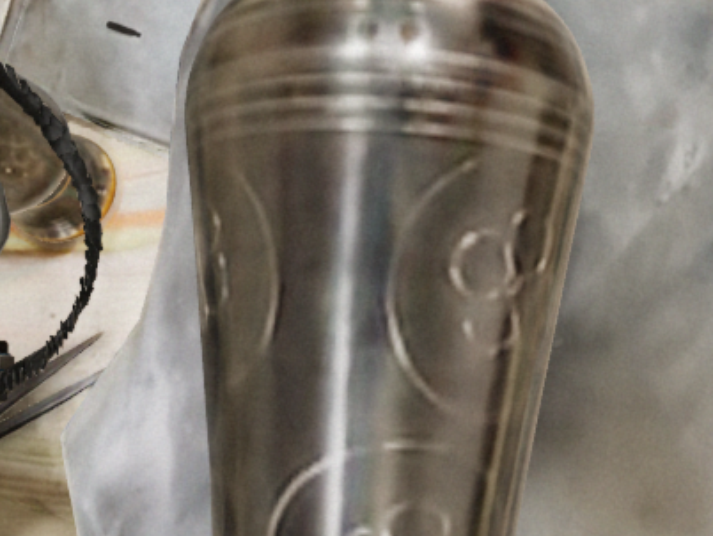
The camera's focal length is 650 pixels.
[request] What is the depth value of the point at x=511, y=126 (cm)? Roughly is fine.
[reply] about 12 cm
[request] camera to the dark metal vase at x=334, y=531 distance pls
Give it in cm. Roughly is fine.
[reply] about 12 cm
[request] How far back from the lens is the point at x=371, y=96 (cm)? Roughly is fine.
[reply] about 11 cm
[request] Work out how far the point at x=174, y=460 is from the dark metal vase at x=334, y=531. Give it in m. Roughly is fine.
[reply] about 0.10 m
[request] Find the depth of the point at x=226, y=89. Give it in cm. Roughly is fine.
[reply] about 12 cm
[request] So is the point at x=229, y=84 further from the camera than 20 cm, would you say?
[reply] nope
